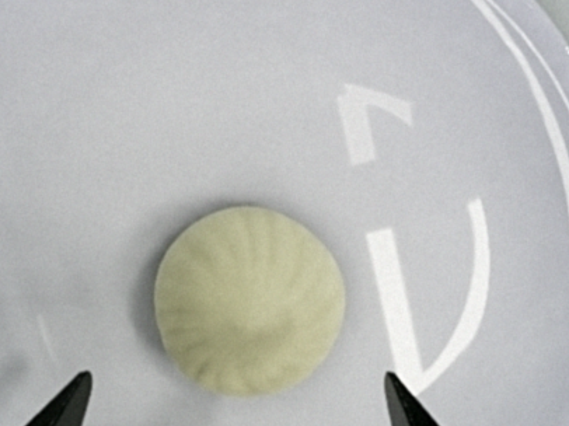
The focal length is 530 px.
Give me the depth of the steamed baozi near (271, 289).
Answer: About 7.3 in.
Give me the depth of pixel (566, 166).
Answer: About 8.7 in.
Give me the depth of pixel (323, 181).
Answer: About 9.1 in.
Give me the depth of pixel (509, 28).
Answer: About 8.4 in.
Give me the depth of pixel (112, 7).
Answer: About 8.6 in.
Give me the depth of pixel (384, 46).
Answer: About 8.9 in.
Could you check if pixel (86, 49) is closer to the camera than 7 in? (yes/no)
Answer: No.
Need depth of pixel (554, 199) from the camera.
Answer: About 8.9 in.
